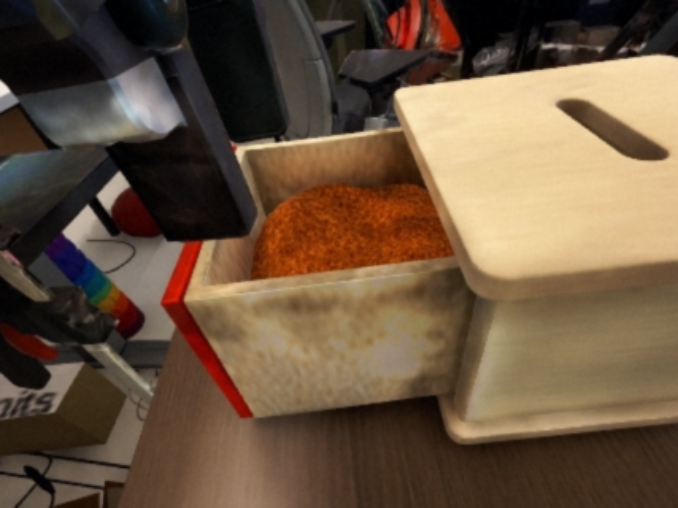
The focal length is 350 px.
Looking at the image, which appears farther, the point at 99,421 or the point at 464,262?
the point at 99,421

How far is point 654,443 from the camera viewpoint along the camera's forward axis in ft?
0.490

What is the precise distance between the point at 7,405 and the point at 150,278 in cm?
58.3

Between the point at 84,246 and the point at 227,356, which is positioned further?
the point at 84,246

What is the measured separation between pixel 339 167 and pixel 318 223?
0.040 metres

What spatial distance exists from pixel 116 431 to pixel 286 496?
0.989 m

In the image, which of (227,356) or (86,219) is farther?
(86,219)

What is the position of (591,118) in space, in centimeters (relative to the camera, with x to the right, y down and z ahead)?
(11.4, -6.1, 15.4)

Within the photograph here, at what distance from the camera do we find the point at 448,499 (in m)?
0.145

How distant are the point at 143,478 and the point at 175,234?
0.487 feet

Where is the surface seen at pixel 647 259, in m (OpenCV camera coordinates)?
(0.076, 0.001, 0.084)

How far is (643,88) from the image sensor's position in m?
0.157

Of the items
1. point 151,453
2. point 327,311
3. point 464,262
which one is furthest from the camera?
point 151,453

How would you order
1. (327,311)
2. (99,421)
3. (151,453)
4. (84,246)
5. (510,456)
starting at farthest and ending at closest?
1. (84,246)
2. (99,421)
3. (151,453)
4. (510,456)
5. (327,311)

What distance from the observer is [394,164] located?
7.97 inches

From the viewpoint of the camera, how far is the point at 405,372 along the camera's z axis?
15.2cm

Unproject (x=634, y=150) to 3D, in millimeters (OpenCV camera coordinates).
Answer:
(115, -40, 132)

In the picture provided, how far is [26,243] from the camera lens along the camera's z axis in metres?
0.251

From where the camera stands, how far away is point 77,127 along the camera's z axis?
52 millimetres

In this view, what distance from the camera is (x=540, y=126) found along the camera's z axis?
142 mm

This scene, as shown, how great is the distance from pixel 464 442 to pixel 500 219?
4.28 inches

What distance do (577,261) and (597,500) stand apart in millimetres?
119

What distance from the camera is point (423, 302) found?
121 millimetres
